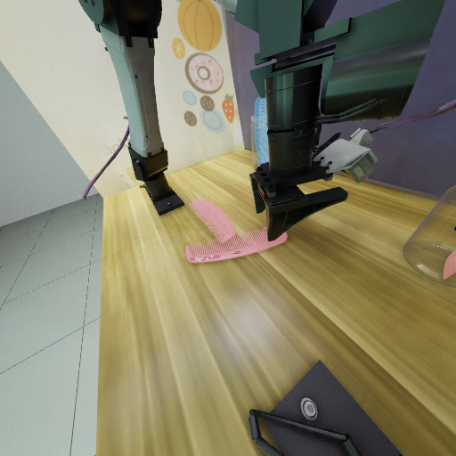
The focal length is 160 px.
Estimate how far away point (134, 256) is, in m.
0.34
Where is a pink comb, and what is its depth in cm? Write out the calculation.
Location: (217, 256)
Edges: (187, 256), (286, 234)
Apparent span = sqrt((286 - 187)^2 + (256 - 234)^2) = 101 px
Real span ≈ 19.2 cm
Distance = focal length * real span / apparent span = 160 * 19.2 / 101 = 30.4 cm
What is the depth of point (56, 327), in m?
1.03
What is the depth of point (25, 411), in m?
0.75
